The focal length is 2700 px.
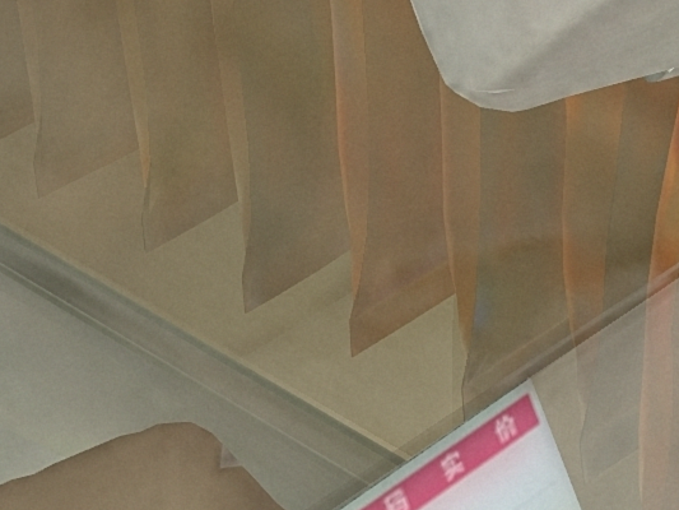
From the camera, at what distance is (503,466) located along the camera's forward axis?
15.08 inches

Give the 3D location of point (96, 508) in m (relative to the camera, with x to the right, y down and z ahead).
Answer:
(-0.043, 0.045, 0.480)

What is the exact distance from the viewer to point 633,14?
1.022 ft

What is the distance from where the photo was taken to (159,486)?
0.479 meters

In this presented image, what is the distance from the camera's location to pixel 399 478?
372mm

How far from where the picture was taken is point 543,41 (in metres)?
0.316

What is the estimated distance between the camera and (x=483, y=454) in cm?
38.1

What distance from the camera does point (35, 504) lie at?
486 mm

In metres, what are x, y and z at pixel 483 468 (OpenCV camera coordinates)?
(0.020, 0.030, 0.381)

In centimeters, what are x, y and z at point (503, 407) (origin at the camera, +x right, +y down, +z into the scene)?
(2.3, 2.2, 38.4)

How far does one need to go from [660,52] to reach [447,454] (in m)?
0.071

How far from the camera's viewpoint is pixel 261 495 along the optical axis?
0.493 metres

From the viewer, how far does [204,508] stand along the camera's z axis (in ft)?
1.567
